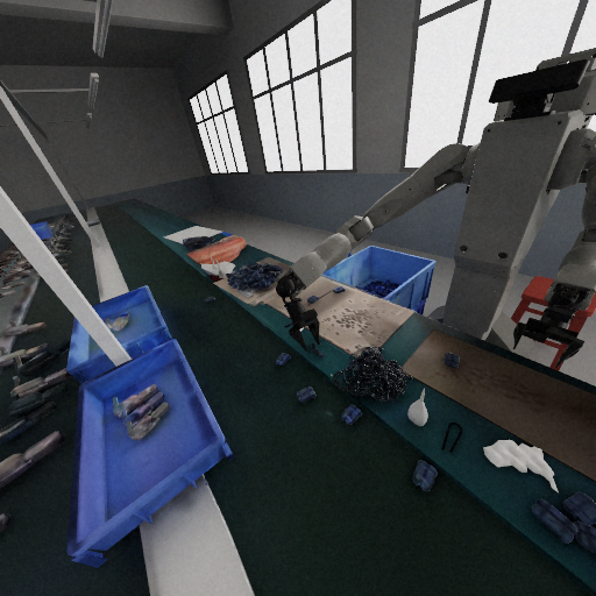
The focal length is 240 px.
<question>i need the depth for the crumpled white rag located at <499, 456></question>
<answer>It's 0.470 meters away.</answer>
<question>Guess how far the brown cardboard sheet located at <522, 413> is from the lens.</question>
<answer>I'd say 0.541 meters.</answer>
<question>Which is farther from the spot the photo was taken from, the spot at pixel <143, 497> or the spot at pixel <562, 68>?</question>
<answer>It would be the spot at pixel <562, 68>.</answer>
